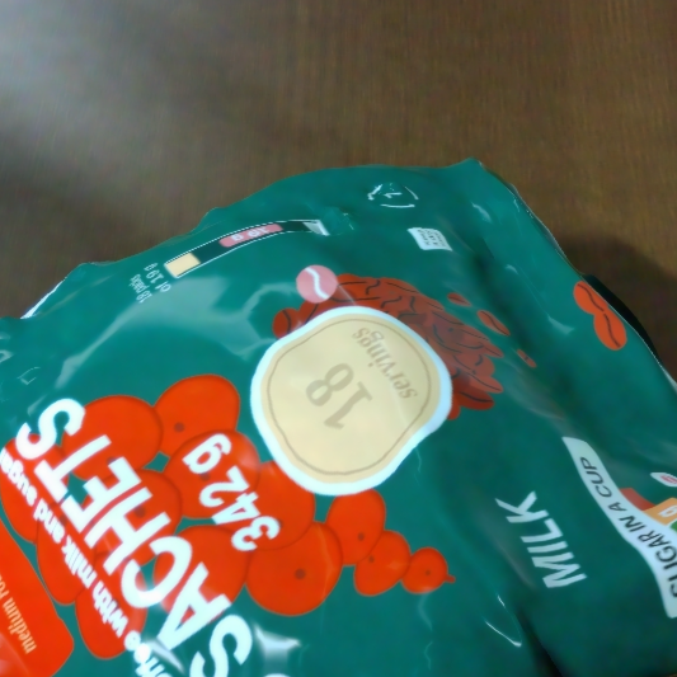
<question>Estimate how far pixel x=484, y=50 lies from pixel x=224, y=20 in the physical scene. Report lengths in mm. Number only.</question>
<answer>93</answer>
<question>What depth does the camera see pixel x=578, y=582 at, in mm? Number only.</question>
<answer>373</answer>
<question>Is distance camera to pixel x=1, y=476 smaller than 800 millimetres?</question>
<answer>yes</answer>
